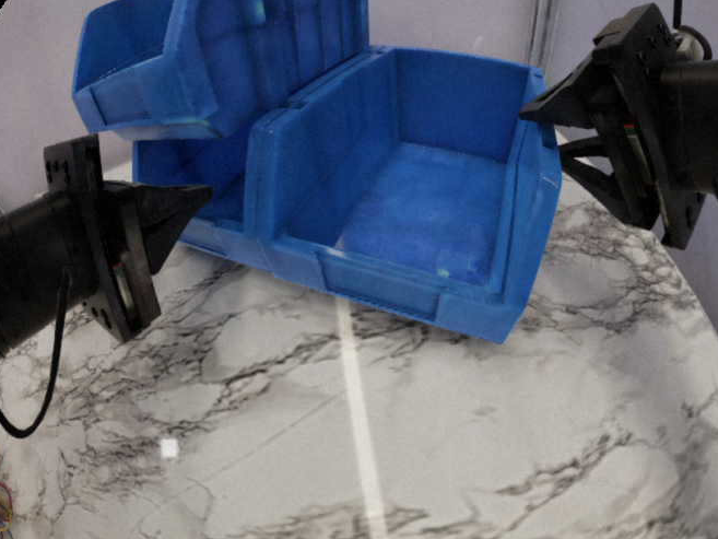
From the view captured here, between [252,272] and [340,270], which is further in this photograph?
[252,272]

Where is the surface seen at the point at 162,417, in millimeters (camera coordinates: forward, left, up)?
(176, 137, -99)

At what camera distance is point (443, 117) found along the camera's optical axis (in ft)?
0.98

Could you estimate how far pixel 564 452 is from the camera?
0.453ft

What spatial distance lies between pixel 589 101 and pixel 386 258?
173mm

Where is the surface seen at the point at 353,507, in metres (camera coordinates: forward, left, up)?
(0.138, 0.005, -0.127)

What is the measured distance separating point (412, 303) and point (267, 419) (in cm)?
11.1

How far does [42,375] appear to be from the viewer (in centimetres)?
19.7

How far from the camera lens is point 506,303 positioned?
0.14m

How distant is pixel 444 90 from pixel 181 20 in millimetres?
253

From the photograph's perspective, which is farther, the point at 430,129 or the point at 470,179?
the point at 430,129

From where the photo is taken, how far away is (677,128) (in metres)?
0.07

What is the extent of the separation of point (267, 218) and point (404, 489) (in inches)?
6.61

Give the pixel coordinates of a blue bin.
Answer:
(454,198)

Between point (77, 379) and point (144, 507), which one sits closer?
point (144, 507)

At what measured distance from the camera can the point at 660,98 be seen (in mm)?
68

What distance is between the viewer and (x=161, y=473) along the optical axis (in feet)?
0.49

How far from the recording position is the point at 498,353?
0.606ft
